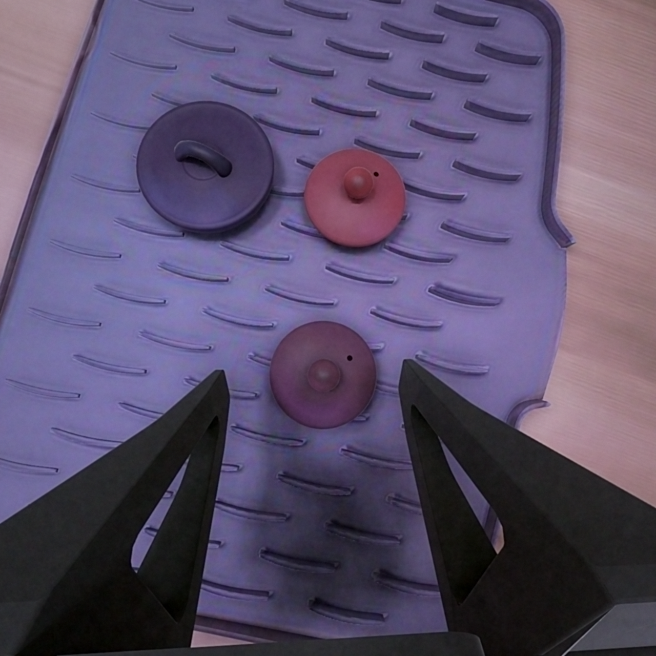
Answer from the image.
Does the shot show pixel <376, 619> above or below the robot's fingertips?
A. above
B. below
B
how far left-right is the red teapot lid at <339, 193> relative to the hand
Right: 0.013 m
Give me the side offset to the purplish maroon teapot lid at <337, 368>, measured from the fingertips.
Right: 0.009 m
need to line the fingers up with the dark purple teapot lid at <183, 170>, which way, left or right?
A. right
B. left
B
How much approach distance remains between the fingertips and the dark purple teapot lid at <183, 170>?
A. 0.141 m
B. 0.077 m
B
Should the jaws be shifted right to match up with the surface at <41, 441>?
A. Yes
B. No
B
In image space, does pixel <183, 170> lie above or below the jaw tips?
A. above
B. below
A
